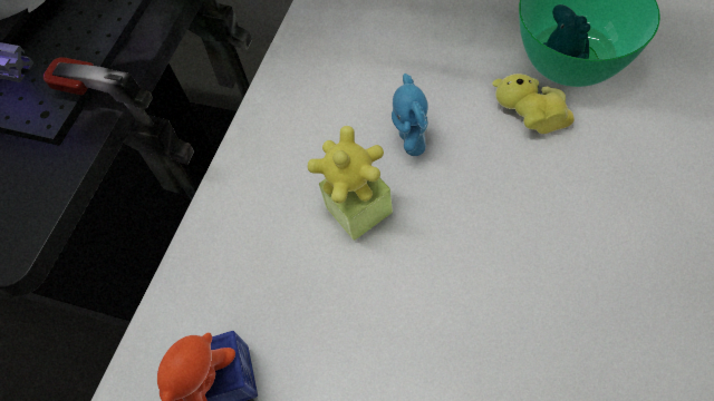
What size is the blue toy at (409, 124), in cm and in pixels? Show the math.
Actual span ~ 8.7 cm
Opposite edges: (409, 75), (409, 154)
Apparent span = 154 - 75 = 79 px
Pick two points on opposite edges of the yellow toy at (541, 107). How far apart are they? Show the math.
Actual span ~ 9.5 cm
Opposite edges: (496, 88), (573, 121)
Apparent span = sqrt((573 - 496)**2 + (121 - 88)**2) = 84 px
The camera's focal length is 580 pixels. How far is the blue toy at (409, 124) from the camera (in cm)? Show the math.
Depth = focal length * actual span / apparent span = 580 * 8.7 / 79 = 63.9 cm
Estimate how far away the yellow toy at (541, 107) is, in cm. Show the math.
Depth = focal length * actual span / apparent span = 580 * 9.5 / 84 = 65.6 cm
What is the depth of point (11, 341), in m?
1.257
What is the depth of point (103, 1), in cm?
66.5
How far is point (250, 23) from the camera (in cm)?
158.3
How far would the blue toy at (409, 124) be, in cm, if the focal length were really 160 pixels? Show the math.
Depth = focal length * actual span / apparent span = 160 * 8.7 / 79 = 17.6 cm
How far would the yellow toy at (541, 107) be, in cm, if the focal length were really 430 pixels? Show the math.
Depth = focal length * actual span / apparent span = 430 * 9.5 / 84 = 48.6 cm
